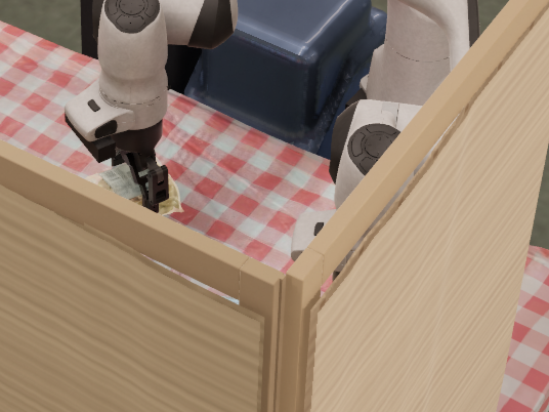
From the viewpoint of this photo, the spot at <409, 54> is 9.4 ft away.
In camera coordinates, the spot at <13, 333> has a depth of 5.6 ft.
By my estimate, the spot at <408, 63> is 9.4 ft from the camera.
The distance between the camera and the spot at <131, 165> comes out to 8.8 ft.
